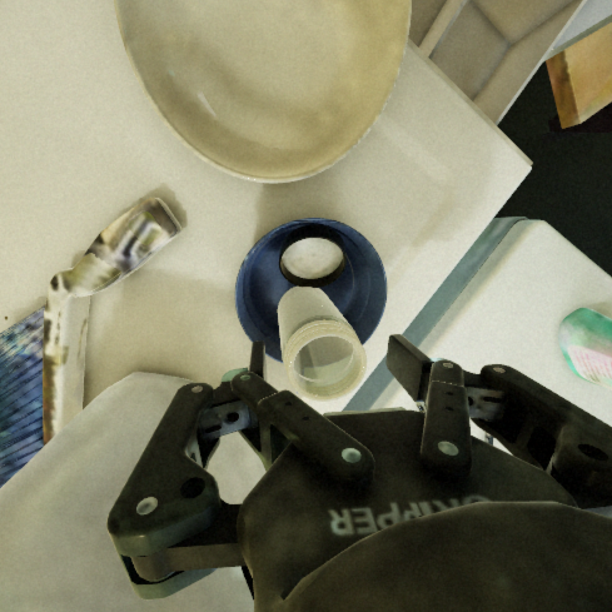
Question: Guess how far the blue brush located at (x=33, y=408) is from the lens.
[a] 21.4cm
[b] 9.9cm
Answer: a

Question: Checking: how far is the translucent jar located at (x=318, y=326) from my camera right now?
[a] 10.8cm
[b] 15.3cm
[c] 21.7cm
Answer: b

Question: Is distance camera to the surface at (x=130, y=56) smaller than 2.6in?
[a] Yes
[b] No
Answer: b

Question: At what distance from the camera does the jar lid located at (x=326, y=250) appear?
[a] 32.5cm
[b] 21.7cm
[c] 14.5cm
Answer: b

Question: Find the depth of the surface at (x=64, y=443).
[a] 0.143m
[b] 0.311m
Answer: a

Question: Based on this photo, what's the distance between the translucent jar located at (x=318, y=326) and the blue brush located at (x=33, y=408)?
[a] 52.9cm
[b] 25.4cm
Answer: b

